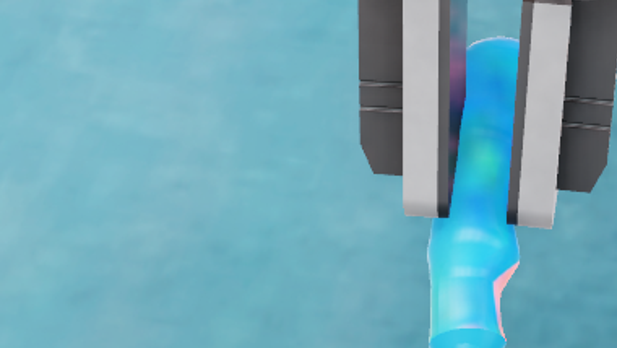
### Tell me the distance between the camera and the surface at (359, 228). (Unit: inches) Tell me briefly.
14.2 inches, roughly.

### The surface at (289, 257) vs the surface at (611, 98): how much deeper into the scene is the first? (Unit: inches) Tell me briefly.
3.3 inches farther.

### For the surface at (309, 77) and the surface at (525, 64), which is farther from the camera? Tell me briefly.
Looks like the surface at (309, 77).

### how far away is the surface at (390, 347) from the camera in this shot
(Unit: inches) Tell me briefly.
The camera is 13.6 inches from the surface at (390, 347).

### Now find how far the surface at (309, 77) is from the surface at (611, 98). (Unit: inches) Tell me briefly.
Best guess: 4.6 inches.

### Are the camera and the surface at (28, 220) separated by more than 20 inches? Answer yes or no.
no

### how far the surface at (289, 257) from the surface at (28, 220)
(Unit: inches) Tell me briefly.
~2.0 inches

